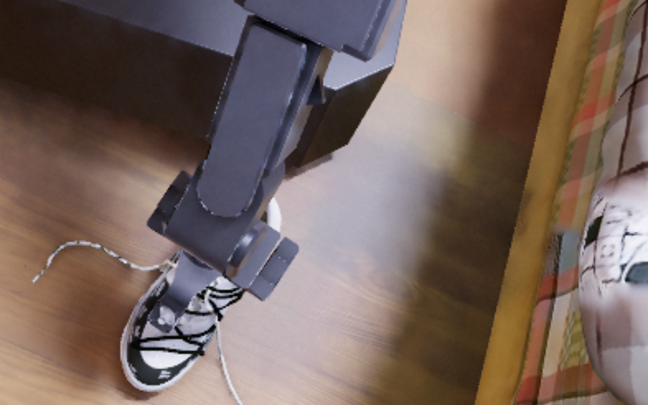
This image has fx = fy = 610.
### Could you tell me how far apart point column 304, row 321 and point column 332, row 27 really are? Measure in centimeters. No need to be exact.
52

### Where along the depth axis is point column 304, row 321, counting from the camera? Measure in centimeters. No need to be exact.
84

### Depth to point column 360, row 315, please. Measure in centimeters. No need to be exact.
86

